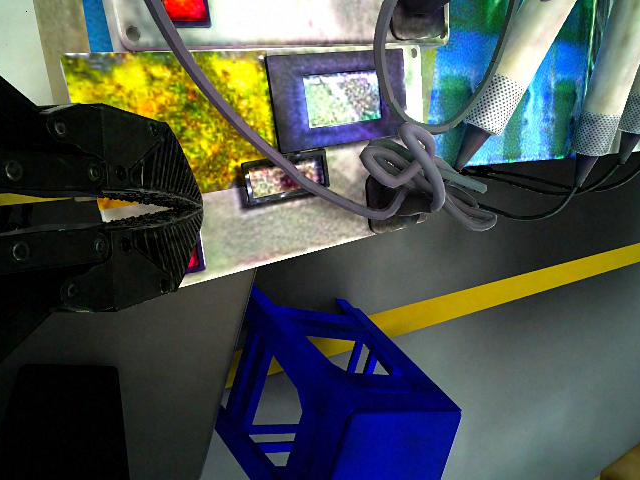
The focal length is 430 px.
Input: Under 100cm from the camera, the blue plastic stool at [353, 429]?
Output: yes
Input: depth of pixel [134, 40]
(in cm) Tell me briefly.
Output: Looking through the camera, pixel [134, 40] is about 20.9cm away.
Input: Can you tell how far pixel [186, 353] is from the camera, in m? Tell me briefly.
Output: The z-distance from the camera to pixel [186, 353] is 0.866m.
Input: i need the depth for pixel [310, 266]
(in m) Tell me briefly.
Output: The distance from the camera to pixel [310, 266] is 1.316m.
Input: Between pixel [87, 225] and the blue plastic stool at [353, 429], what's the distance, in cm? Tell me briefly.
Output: As the crow flies, pixel [87, 225] to the blue plastic stool at [353, 429] is 71.2cm.
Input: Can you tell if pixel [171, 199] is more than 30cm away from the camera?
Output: no
